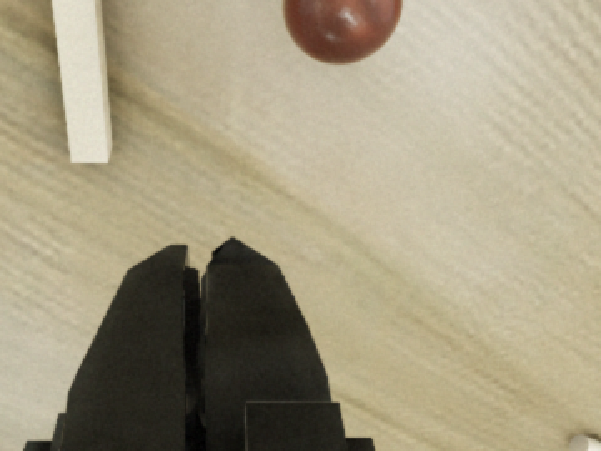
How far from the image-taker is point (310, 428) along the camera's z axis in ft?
0.26

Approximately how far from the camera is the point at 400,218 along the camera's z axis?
214 mm

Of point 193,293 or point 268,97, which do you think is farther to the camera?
point 268,97

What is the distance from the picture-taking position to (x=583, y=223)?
222mm

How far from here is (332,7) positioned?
0.338 ft

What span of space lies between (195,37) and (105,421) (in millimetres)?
119

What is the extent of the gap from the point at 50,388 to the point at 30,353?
0.02 m

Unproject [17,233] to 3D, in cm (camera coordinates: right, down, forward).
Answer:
(-8.4, 0.2, 20.3)

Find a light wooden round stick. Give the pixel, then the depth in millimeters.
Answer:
(583, 446), 276 millimeters

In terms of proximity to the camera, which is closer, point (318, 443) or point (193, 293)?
point (318, 443)

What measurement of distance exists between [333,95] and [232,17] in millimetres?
34

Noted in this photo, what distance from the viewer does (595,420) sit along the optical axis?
27.6 cm

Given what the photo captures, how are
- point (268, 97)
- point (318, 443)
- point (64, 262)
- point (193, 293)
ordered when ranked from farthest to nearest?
point (64, 262)
point (268, 97)
point (193, 293)
point (318, 443)

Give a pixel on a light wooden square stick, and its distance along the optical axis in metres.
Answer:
[85,115], 0.173 metres

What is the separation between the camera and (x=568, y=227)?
0.730ft

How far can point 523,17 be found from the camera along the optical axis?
0.18m

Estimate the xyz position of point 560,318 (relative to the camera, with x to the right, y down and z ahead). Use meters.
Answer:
(0.084, 0.031, 0.244)

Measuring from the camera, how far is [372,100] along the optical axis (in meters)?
0.19

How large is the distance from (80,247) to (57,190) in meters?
0.02
